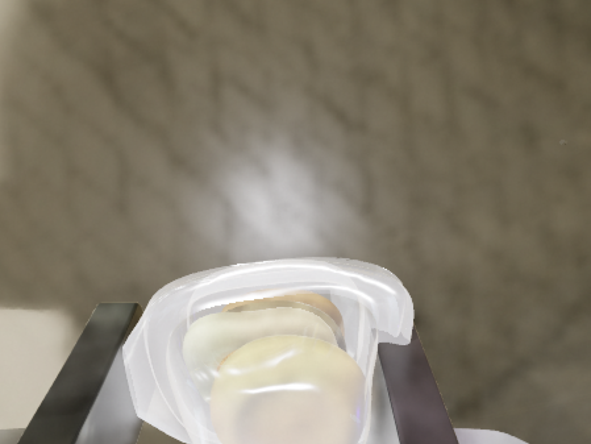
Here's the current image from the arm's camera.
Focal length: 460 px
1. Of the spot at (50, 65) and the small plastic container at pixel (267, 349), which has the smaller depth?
small plastic container at pixel (267, 349)
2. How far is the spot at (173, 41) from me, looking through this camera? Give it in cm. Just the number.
9.5
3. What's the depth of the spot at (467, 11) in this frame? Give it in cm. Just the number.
9.6
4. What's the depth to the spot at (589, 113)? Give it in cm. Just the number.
10.2
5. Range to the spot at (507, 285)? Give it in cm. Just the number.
11.3
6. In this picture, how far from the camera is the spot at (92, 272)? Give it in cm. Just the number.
10.8
